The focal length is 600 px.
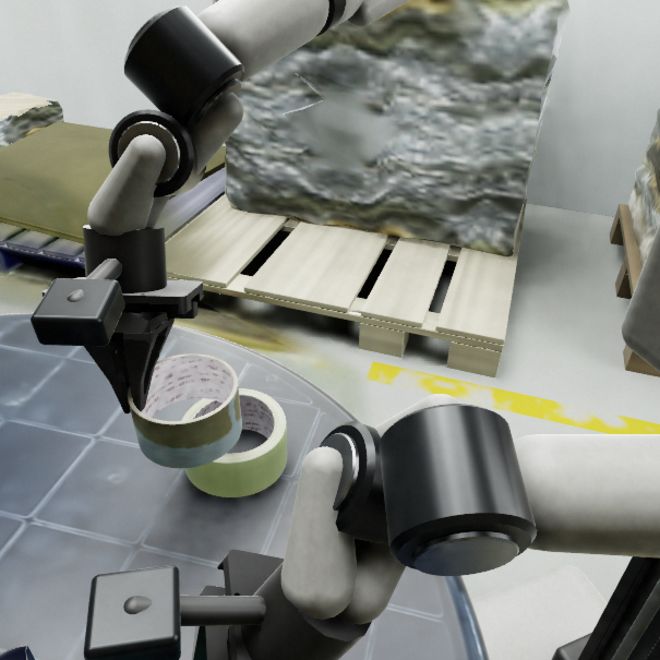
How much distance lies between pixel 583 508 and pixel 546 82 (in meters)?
1.772

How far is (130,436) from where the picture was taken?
2.005 ft

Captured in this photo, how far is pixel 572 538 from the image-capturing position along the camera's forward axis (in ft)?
0.851

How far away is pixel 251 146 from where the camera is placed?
2173 mm

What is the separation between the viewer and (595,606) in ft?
3.295

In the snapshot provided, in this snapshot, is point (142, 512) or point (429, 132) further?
point (429, 132)

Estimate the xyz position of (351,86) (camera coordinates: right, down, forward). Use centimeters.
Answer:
(7.2, -78.7, 193.6)

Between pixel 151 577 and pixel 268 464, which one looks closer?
pixel 151 577

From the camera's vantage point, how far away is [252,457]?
1.729ft

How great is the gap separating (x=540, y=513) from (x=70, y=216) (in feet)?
7.388

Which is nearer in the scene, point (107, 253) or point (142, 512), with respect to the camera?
point (107, 253)

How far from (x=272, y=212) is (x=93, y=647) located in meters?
2.103

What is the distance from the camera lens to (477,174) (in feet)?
6.414

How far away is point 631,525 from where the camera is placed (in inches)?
10.20

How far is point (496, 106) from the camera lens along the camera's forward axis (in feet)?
5.997

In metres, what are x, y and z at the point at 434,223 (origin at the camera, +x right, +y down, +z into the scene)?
(0.370, -0.377, 2.097)

